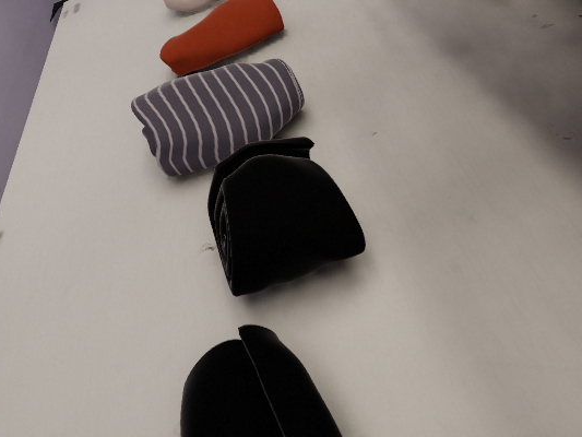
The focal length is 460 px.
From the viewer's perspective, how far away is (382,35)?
13.42 inches

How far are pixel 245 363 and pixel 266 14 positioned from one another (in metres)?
0.304

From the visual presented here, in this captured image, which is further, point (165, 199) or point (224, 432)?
point (165, 199)

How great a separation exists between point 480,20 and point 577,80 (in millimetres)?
90

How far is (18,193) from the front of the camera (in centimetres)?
37.2

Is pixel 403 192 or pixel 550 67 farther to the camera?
pixel 550 67

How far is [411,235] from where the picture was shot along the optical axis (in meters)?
0.228

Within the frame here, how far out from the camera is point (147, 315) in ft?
0.828

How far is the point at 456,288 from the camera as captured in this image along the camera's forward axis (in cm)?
20.3

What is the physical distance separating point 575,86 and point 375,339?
18.2cm

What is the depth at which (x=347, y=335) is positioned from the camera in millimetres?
207

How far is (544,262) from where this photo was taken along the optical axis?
197 millimetres

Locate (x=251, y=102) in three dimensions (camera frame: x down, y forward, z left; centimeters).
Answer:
(-7.2, 28.7, 2.4)

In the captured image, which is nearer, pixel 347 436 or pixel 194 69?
pixel 347 436

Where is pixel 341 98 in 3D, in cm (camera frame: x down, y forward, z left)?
(-8.1, 31.1, -3.4)

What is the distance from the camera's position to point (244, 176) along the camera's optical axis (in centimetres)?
20.7

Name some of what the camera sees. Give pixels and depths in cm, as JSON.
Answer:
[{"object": "striped rolled cloth", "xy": [187, 113], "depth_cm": 28.9}, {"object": "black rolled cloth", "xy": [251, 195], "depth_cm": 20.1}, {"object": "rust-red rolled cloth", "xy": [183, 55], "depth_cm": 37.6}]

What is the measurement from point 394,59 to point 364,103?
0.152 feet
